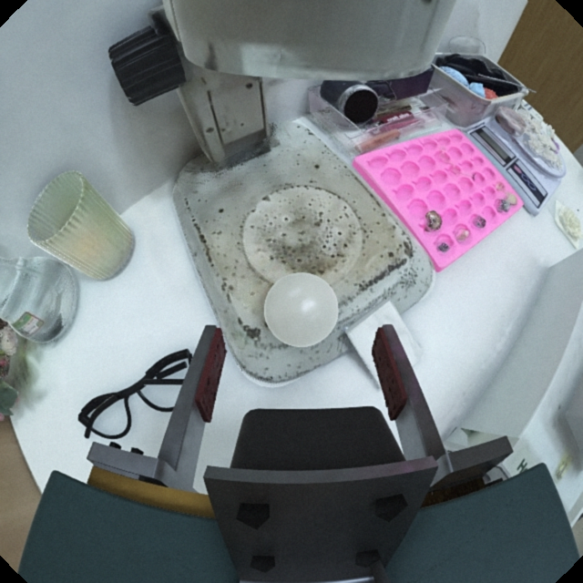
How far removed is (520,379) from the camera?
0.503 feet

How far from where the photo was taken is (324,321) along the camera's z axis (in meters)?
0.15

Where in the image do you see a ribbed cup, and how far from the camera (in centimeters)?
[68,215], 18.3 centimeters

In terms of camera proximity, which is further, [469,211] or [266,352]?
[469,211]

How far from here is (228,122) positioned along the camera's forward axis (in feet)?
0.62

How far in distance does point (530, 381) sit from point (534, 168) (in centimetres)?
32.1

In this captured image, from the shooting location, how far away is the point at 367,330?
0.19m

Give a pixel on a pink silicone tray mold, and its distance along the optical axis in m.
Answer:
(461, 203), 0.235 m

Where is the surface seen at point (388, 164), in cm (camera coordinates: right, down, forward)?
(10.0, -13.1, 24.7)

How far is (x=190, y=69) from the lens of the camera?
0.422ft

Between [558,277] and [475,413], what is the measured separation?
17.8 cm

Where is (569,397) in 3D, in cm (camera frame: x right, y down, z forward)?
(20.7, 7.9, 11.3)

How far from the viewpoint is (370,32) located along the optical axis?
3.7 cm

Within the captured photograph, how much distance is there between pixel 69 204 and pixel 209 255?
5.89 inches

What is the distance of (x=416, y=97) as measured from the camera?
291mm

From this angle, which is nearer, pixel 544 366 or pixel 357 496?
pixel 357 496

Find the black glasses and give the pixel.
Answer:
[157,389]

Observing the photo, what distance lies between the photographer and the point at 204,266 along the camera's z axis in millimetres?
208

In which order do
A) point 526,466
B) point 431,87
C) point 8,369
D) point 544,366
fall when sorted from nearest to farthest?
point 526,466, point 544,366, point 8,369, point 431,87

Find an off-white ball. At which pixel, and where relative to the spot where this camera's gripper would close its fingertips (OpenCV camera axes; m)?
[291,316], offset (-0.004, -0.009, 0.026)

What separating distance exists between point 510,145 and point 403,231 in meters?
0.28

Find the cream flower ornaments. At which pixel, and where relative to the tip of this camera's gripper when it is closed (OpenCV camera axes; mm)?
[537, 145], offset (353, -234, 111)
